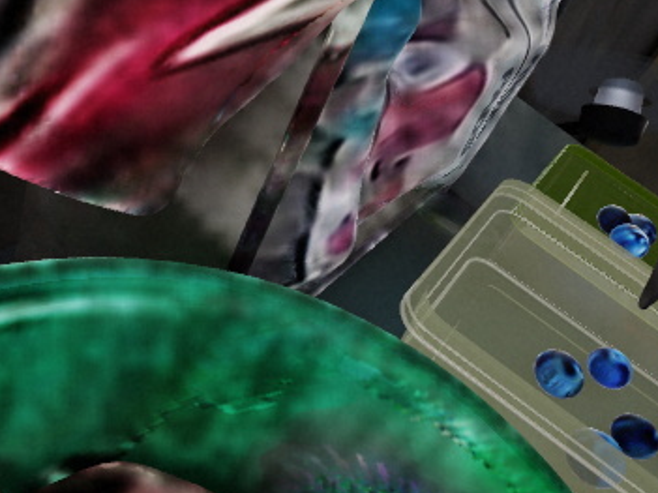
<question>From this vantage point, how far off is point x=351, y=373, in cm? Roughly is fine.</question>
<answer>about 22 cm</answer>
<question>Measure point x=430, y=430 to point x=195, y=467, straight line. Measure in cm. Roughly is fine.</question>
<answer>about 8 cm</answer>
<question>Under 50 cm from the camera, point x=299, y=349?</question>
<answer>yes</answer>
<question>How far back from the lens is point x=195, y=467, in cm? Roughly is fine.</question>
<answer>about 24 cm</answer>
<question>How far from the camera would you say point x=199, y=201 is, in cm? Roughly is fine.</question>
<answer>about 23 cm</answer>
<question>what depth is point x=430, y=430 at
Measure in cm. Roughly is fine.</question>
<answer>about 21 cm</answer>
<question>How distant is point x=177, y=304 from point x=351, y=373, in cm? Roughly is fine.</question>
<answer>about 5 cm</answer>
